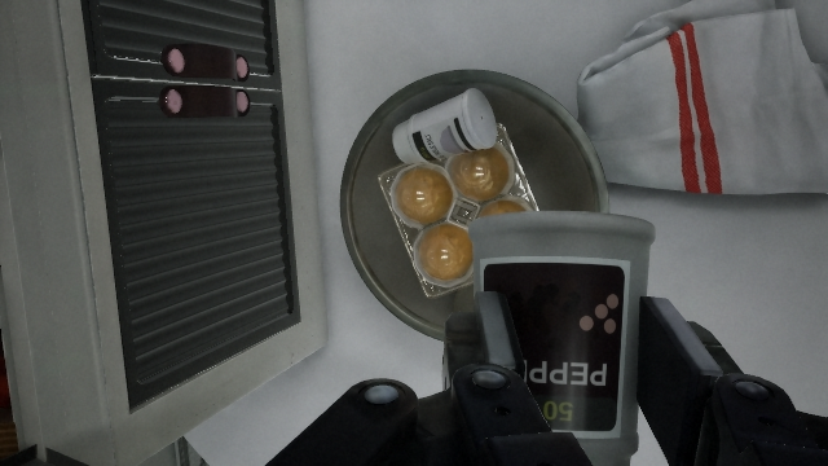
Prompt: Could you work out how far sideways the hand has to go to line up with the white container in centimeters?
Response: Looks like 0.9 centimetres to the left.

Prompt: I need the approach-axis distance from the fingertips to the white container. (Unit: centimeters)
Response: Close to 34.7 centimetres.

